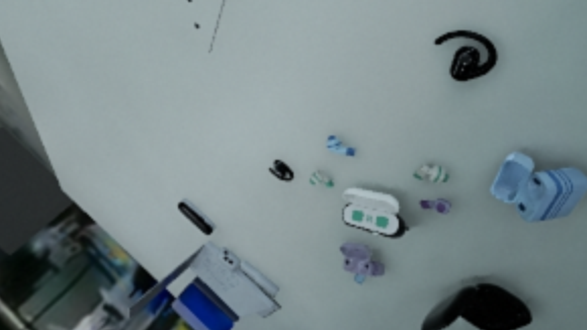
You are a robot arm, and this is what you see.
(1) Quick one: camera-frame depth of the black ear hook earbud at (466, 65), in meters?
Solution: The depth of the black ear hook earbud at (466, 65) is 0.283 m.
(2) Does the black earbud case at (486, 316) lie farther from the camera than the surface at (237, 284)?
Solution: nope
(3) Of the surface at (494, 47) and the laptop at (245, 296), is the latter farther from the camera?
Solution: yep
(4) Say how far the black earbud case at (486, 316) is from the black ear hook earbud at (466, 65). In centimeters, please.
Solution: The estimated distance from the black ear hook earbud at (466, 65) to the black earbud case at (486, 316) is 33.9 cm.
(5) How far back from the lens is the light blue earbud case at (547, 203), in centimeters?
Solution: Measured from the camera, the light blue earbud case at (547, 203) is 30.8 cm away.
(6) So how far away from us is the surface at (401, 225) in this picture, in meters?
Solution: The estimated depth of the surface at (401, 225) from the camera is 0.438 m.
